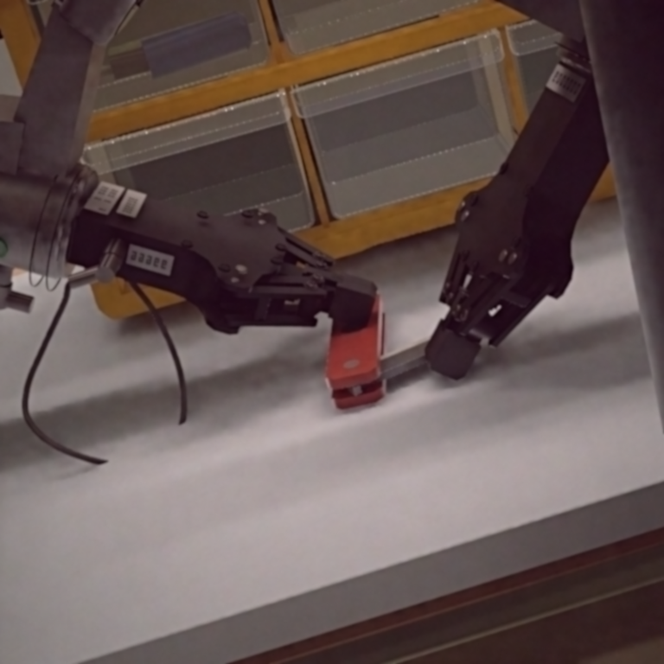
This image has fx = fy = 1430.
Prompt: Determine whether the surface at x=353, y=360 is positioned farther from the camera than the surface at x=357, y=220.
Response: Nope.

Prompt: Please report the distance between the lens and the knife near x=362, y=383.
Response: 25.0 inches.

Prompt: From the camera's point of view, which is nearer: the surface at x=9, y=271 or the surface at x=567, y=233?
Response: The surface at x=567, y=233.

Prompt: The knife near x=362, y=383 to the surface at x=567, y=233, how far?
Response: 4.4 inches.

